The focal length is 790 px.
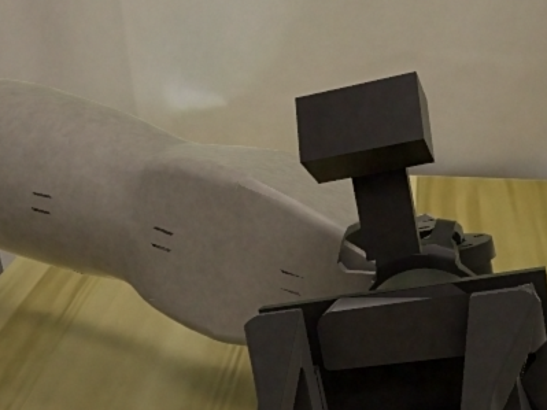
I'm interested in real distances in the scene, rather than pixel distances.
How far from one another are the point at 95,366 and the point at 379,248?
33.3 cm

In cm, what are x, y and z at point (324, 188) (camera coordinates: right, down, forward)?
(2.6, -0.8, 40.8)

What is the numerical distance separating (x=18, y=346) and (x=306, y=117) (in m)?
0.397

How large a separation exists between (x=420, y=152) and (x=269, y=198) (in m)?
0.125

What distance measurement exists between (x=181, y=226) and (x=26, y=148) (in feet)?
0.344

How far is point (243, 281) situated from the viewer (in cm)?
39.1

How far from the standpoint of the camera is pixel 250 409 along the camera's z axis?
513 millimetres

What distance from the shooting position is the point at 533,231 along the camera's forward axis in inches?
27.87

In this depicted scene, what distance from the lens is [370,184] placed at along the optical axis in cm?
28.8

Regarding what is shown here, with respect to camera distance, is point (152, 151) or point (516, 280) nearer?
point (516, 280)

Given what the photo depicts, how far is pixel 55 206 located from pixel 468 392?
0.288 meters

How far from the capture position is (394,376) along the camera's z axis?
0.279 meters

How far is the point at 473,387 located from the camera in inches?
8.05

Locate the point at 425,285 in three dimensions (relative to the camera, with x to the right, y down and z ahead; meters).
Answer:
(0.053, 0.028, 0.272)

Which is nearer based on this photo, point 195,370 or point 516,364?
point 516,364

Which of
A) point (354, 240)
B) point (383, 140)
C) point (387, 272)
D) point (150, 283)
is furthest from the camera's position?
point (354, 240)

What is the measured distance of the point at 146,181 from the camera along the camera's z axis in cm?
41.5

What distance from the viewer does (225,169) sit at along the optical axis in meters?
0.392

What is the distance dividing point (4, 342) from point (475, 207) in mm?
437

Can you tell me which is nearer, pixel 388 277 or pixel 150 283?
pixel 388 277

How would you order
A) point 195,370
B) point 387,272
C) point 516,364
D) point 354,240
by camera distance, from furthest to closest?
point 195,370
point 354,240
point 387,272
point 516,364

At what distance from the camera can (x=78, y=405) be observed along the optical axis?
524 mm

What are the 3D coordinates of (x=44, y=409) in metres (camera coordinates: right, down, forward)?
(-0.153, 0.136, 0.522)
